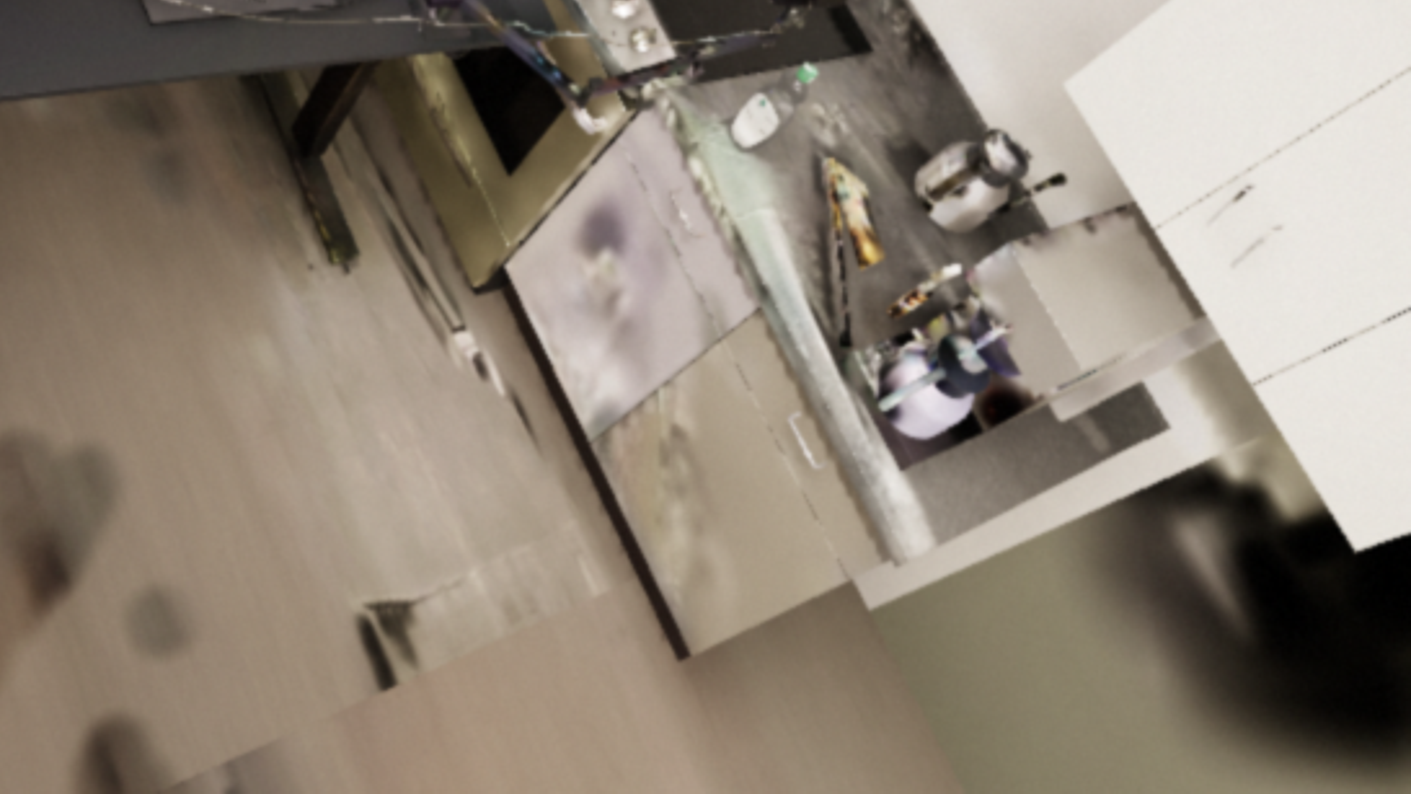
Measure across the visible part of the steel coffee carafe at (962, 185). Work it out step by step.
Real size ~ 21.6 cm
Opposite edges: (930, 214), (1015, 139)
Size in pixels = sqrt((1015 - 930)**2 + (214 - 139)**2) = 113 px
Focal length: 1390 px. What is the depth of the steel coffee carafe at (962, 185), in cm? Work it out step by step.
Distance = focal length * real size / size in pixels = 1390 * 21.6 / 113 = 265.7 cm
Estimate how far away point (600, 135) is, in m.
2.745
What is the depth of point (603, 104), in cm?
271.8
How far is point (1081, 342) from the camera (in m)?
2.092
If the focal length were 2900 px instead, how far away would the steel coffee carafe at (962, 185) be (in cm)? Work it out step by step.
Distance = focal length * real size / size in pixels = 2900 * 21.6 / 113 = 554.3 cm
